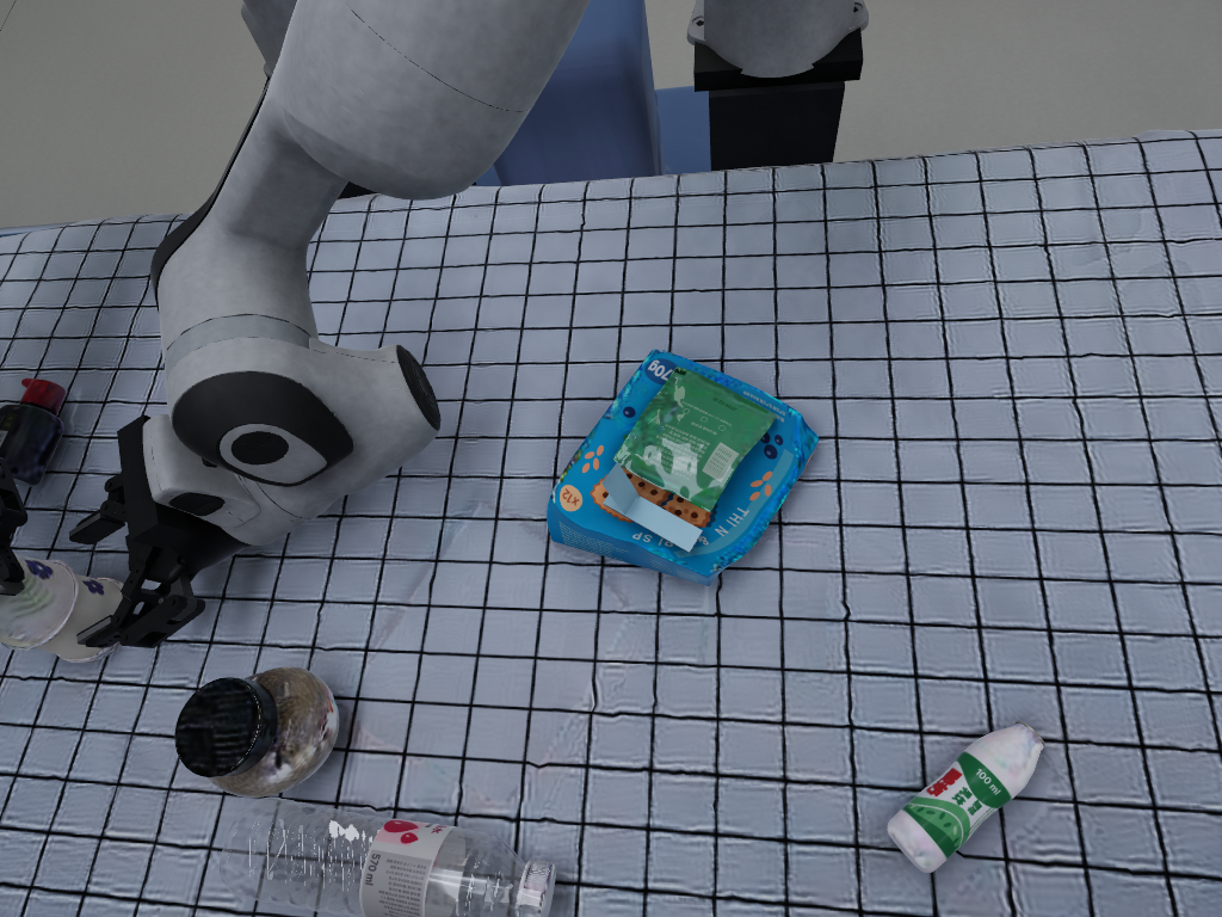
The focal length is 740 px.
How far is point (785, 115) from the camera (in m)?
0.805
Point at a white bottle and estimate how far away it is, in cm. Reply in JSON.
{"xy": [963, 791], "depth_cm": 47.4}
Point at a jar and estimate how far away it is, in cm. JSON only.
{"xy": [285, 757], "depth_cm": 51.2}
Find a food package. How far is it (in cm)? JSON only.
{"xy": [701, 435], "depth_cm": 56.9}
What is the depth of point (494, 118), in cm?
33.8
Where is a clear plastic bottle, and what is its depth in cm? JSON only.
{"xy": [382, 850], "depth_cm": 48.6}
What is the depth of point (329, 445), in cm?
48.8
